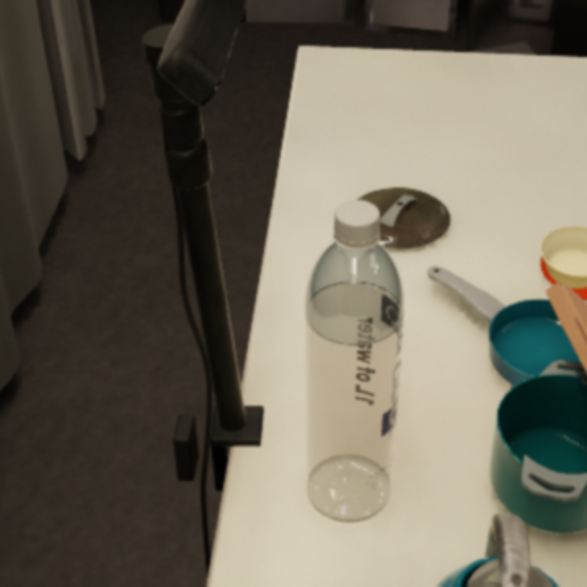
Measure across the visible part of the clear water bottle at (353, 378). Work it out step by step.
Actual span ≈ 7.1 cm
Opposite edges: (304, 378), (399, 378)
Apparent span = 399 - 304 = 95 px
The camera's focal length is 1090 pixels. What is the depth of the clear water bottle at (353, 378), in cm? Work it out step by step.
Distance from the camera = focal length × actual span / apparent span = 1090 × 7.1 / 95 = 81.5 cm
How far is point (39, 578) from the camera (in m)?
1.77
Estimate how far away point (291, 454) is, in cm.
97.0
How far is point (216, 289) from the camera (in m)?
0.88
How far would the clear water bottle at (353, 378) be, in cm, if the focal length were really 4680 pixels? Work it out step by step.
Distance from the camera = focal length × actual span / apparent span = 4680 × 7.1 / 95 = 349.8 cm
